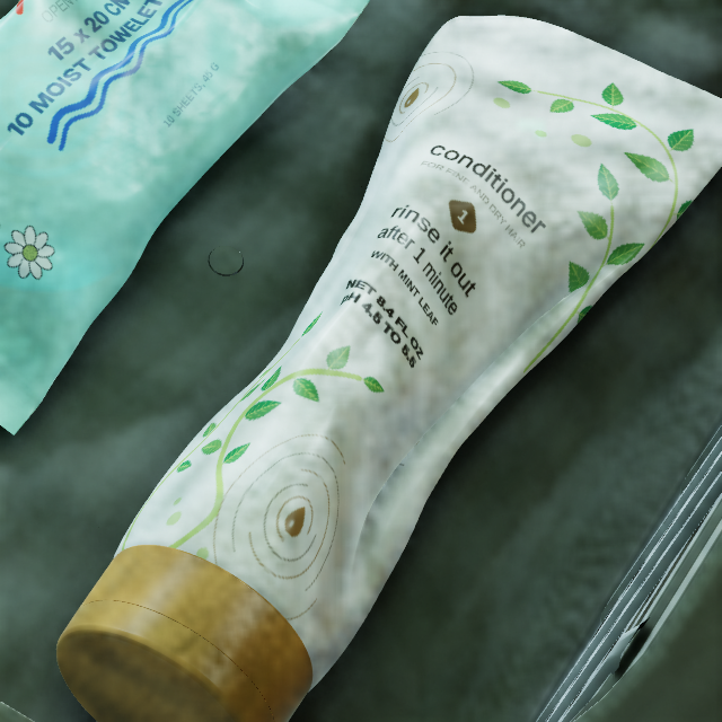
Seen from the camera, the white tube bottle near (x=545, y=158) lies at a depth of 64.2 cm.
Seen from the camera, the point at (x=720, y=373) lies at a depth of 65.2 cm.
Seen from the camera, the point at (x=187, y=711) lies at a depth of 56.6 cm.
Seen from the camera, the point at (x=186, y=496) lies at a depth of 57.8 cm.
Seen from the camera, the point at (x=274, y=659) lies at a depth of 56.5 cm.
